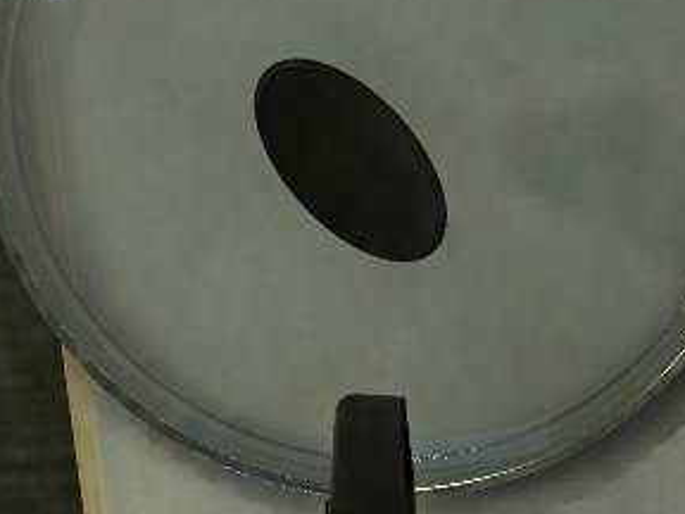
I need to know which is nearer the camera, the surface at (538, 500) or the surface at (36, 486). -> The closer one is the surface at (538, 500).
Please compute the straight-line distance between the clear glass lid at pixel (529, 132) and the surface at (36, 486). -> Approximately 0.654 m.
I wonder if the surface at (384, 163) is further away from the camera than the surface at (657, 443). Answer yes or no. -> No.
